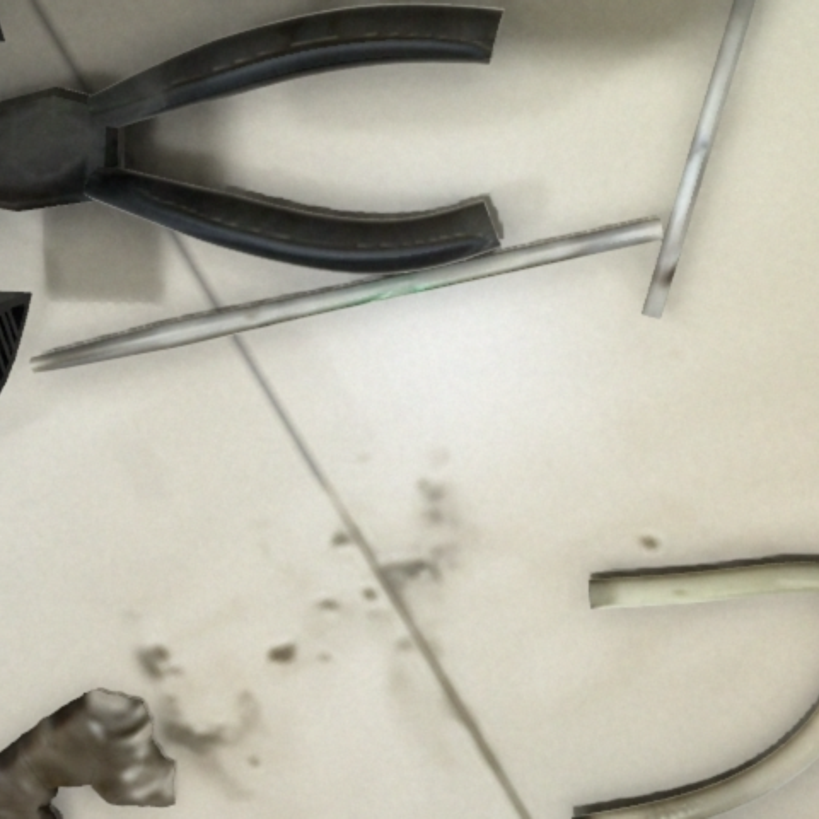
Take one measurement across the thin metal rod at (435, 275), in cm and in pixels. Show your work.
Real size ≈ 14.8 cm
Opposite edges: (30, 366), (661, 225)
Size in pixels = √((661 - 30)² + (366 - 225)²) = 647 px
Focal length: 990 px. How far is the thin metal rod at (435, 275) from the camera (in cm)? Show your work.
Depth = focal length · real size / size in pixels = 990 · 14.8 / 647 = 22.6 cm
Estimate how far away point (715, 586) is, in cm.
22.5
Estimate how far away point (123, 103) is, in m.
0.215
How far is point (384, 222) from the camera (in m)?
0.215
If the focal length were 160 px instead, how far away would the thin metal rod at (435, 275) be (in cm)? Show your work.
Depth = focal length · real size / size in pixels = 160 · 14.8 / 647 = 3.7 cm
